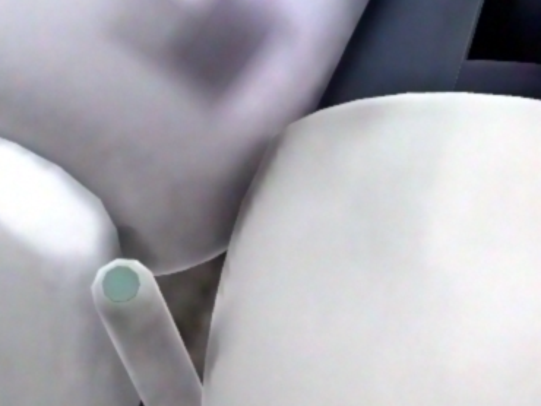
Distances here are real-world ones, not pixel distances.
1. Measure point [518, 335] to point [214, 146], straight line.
6.7 cm.
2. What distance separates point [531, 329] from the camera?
22.4 cm.
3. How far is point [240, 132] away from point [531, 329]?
6.8 cm.
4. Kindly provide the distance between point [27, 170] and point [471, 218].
7.8 cm.
